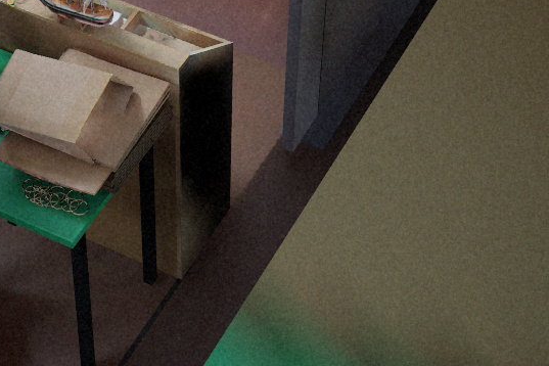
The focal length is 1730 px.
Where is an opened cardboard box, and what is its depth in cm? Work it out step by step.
Location: (47, 84)
Edge pixels: (40, 143), (72, 63)
Size in pixels = √((72 − 40)² + (143 − 63)²) = 86 px
Real size ≈ 22.0 cm
Distance = focal length × real size / size in pixels = 1730 × 22.0 / 86 = 442.6 cm
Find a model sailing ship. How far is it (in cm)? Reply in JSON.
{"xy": [53, 0], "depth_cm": 458.7}
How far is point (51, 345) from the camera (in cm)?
501.9
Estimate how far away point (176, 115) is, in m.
4.653
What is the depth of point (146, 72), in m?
4.586
